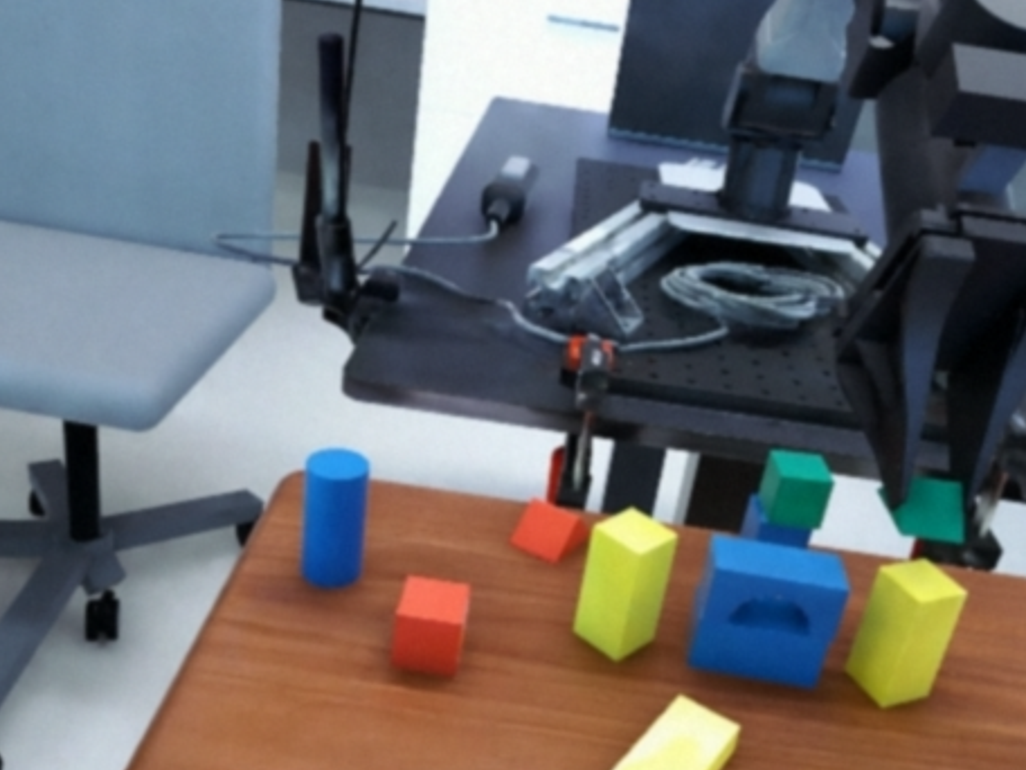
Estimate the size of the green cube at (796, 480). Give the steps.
Actual size ≈ 4.0 cm
Endpoints: (791, 526), (800, 452)
Apparent size = √((800 − 791)² + (526 − 452)²) = 75 px
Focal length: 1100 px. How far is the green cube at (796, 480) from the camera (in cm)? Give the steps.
Distance = focal length × actual size ÷ apparent size = 1100 × 4.0 ÷ 75 = 58.7 cm
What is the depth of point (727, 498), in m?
0.814
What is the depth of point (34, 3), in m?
1.528
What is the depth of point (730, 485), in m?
0.809
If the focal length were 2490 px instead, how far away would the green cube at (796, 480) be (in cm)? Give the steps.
Distance = focal length × actual size ÷ apparent size = 2490 × 4.0 ÷ 75 = 132.8 cm
